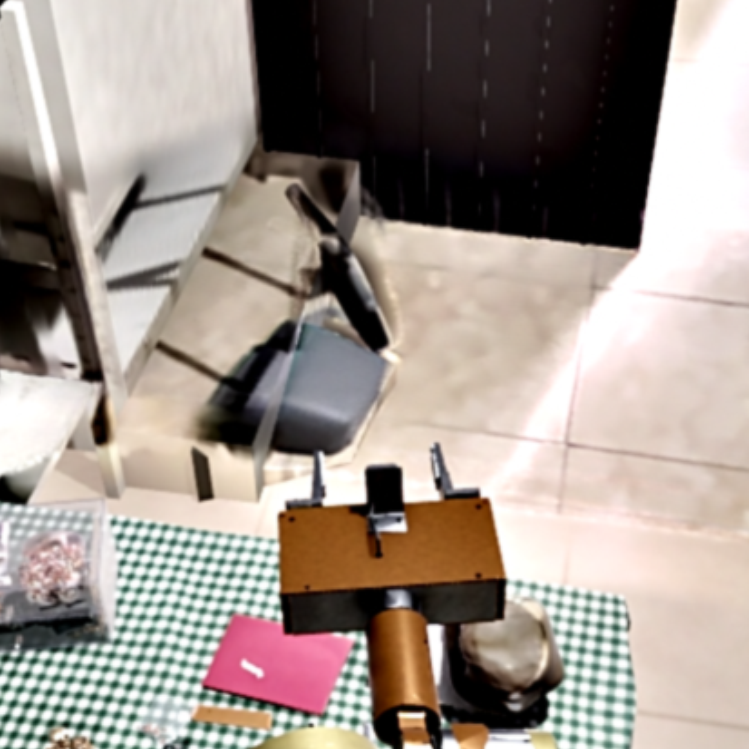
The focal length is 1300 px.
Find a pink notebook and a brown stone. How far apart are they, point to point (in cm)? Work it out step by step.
Pink notebook: pixel (283, 671), depth ≈ 124.0 cm
Brown stone: pixel (477, 666), depth ≈ 115.6 cm
Difference in the image plane ≈ 18.0 cm
Depth difference = 124.0 - 115.6 = 8.4 cm
Distance = √(difference in the image plane² + depth difference²) = √(18.0² + 8.4²) = 19.9 cm
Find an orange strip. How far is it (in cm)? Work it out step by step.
Pixel: (242, 715)
Edges: (192, 712), (270, 721)
Size in pixels = √((270 - 192)² + (721 - 712)²) = 79 px
Real size ≈ 7.4 cm
Depth = focal length × real size / size in pixels = 1300 × 7.4 / 79 = 121.8 cm
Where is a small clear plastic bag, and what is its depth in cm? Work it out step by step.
Pixel: (175, 713)
Edges: (152, 737), (178, 698)
Size in pixels = √((178 - 152)² + (737 - 698)²) = 47 px
Real size ≈ 4.6 cm
Depth = focal length × real size / size in pixels = 1300 × 4.6 / 47 = 127.2 cm
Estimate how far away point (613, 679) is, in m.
1.236
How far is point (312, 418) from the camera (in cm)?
251.3
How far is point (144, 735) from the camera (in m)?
1.197
